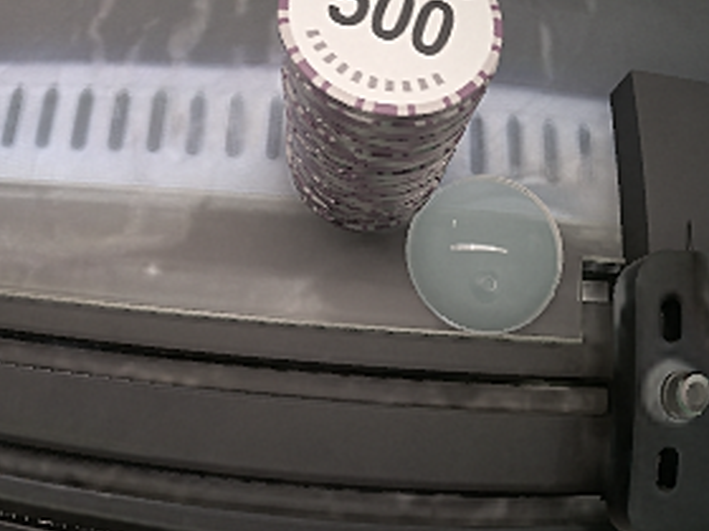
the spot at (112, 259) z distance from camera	16.9 cm
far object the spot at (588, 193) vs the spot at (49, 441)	The spot at (588, 193)
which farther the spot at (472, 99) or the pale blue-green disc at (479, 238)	The pale blue-green disc at (479, 238)
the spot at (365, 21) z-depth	11.2 cm
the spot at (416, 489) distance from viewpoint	16.5 cm
